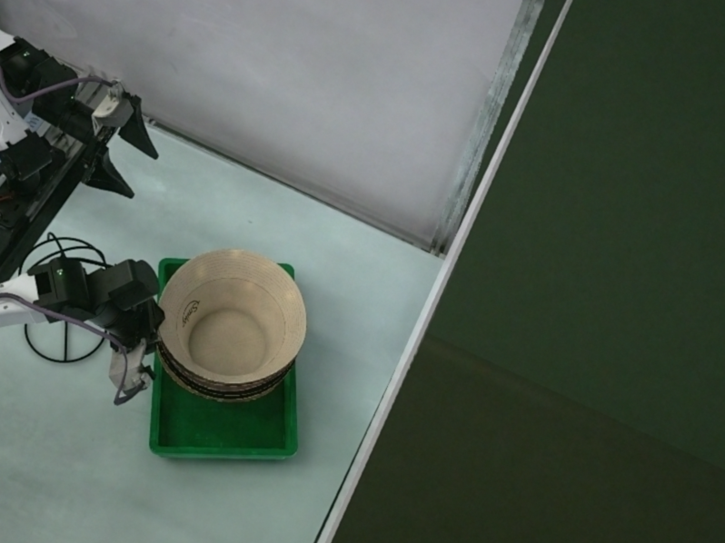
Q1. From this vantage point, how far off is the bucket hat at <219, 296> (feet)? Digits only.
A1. 6.2

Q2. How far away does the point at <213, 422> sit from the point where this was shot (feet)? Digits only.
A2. 6.2

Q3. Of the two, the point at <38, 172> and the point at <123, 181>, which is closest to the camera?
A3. point at <123, 181>

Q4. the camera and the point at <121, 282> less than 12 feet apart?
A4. yep

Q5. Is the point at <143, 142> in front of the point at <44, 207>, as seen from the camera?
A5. yep

